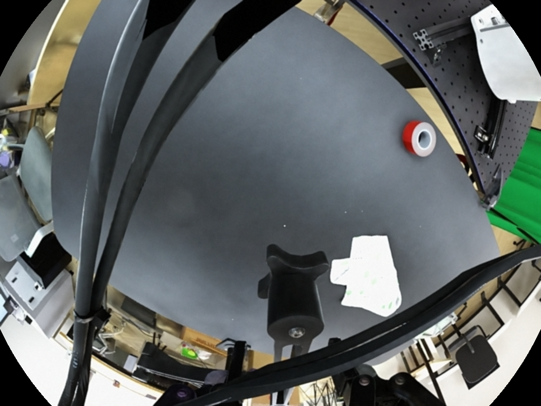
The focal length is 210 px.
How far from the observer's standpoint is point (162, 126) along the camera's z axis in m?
0.02

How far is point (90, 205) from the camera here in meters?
0.03

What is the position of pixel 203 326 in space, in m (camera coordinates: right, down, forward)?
(-0.175, 0.321, 0.447)

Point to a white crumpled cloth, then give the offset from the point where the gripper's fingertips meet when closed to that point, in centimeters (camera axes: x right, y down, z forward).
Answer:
(379, 287), offset (20.6, 7.3, 23.5)

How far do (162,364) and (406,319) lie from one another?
14.02 inches

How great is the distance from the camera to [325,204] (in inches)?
11.87

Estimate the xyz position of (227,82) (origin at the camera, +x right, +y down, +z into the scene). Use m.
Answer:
(-0.055, -0.156, 0.231)

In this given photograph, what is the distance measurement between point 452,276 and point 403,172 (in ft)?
1.34

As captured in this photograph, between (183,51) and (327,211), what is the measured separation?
315 millimetres

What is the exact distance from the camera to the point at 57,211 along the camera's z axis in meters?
0.31

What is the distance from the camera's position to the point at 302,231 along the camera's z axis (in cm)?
32.1

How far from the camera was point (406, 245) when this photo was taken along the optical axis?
33.7 cm

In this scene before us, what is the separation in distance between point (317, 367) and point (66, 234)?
2.052ft

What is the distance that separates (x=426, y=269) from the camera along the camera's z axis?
36.9 centimetres

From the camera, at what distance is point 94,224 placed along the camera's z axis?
30mm

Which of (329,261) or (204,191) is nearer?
(204,191)

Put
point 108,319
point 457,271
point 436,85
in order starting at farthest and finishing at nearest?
point 457,271
point 436,85
point 108,319

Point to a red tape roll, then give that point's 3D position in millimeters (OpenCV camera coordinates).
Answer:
[428,147], at (234, -82, 235)
